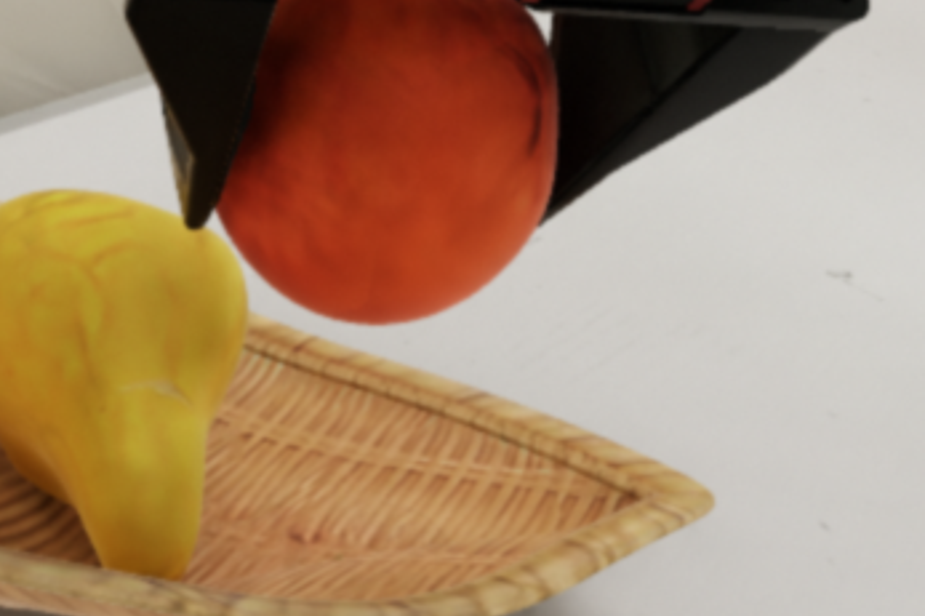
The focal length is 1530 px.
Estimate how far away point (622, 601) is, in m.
0.358
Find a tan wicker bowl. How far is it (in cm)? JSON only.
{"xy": [342, 468], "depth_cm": 36.6}
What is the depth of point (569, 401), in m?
0.439
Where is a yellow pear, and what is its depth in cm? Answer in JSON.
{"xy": [97, 361], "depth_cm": 31.1}
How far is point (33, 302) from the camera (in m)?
0.314
